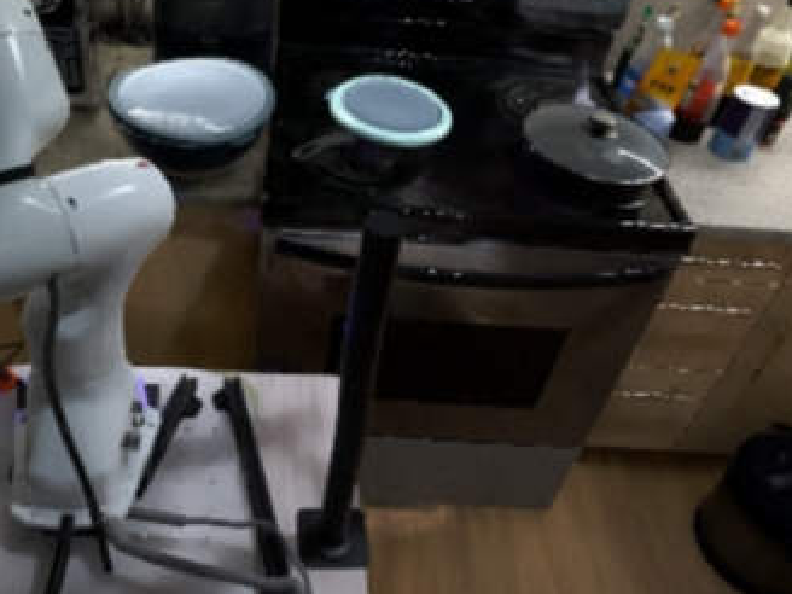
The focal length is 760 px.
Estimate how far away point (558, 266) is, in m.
1.372
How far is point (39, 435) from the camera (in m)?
0.894
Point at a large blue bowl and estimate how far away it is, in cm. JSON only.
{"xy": [199, 158], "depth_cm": 131.2}
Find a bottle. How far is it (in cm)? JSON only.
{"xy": [711, 71], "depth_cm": 156.3}
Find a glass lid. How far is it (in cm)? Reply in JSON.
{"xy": [556, 138], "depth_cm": 136.0}
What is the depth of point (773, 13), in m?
1.797
